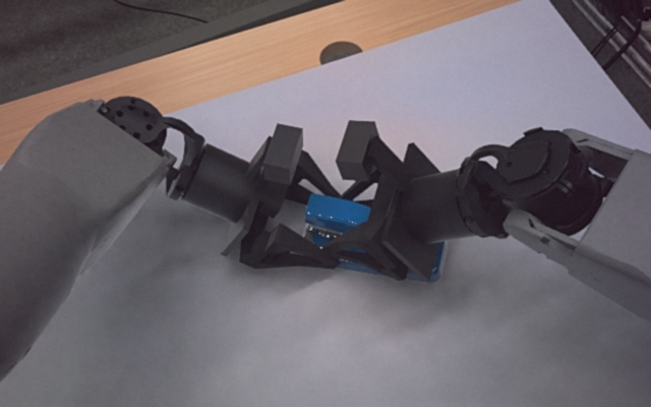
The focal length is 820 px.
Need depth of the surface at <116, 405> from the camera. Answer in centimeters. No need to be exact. 71 centimetres
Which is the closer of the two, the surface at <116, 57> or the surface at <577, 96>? the surface at <577, 96>
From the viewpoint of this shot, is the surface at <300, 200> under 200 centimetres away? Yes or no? yes
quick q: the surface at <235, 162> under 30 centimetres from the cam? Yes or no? no
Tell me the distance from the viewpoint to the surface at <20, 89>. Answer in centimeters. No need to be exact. 177 centimetres
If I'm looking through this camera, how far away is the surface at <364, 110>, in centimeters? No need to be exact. 87 centimetres
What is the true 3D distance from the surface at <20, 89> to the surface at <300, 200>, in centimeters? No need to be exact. 119 centimetres
